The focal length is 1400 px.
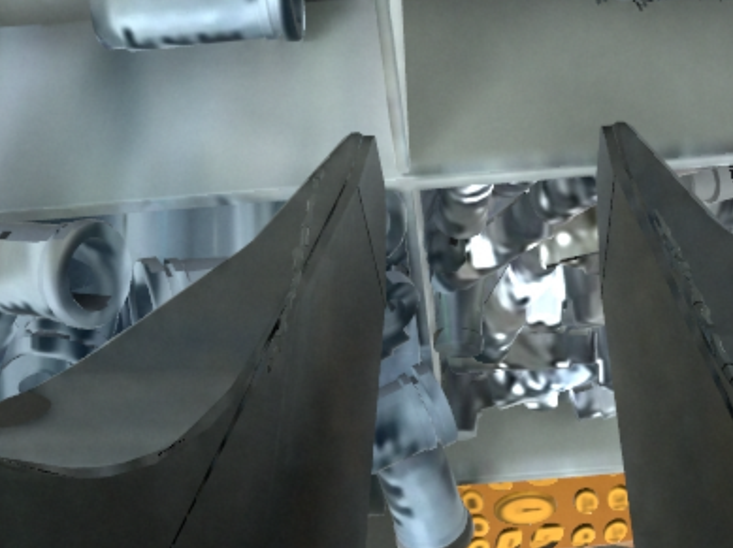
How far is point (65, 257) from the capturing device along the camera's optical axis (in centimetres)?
18.3

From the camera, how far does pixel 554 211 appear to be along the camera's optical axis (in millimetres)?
218

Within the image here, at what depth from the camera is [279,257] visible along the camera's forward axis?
109 mm

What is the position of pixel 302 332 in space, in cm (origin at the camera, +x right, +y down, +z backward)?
(-0.5, 0.4, -10.3)

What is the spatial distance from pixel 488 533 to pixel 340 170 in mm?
211

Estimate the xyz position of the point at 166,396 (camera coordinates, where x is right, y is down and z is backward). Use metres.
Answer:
(-0.012, 0.007, -0.084)

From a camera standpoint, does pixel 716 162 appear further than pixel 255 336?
Yes

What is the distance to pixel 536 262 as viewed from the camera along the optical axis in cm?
23.2

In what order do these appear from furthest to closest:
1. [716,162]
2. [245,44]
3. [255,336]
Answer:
[245,44] > [716,162] > [255,336]

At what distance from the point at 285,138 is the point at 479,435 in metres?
0.086

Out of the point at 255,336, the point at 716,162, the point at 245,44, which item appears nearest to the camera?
the point at 255,336

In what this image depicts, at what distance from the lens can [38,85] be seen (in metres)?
0.215

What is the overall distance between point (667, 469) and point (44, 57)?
14.2 cm

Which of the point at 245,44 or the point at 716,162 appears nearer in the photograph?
the point at 716,162

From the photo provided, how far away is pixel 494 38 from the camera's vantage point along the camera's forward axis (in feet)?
0.693

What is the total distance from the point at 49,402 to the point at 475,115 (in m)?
0.127

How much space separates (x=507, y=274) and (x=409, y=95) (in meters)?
0.045

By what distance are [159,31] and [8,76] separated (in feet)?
0.086

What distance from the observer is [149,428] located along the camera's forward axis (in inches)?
3.01

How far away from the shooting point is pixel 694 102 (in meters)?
0.199

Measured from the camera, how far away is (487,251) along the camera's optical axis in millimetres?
227

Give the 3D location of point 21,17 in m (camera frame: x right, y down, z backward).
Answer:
(-0.054, -0.040, -0.223)
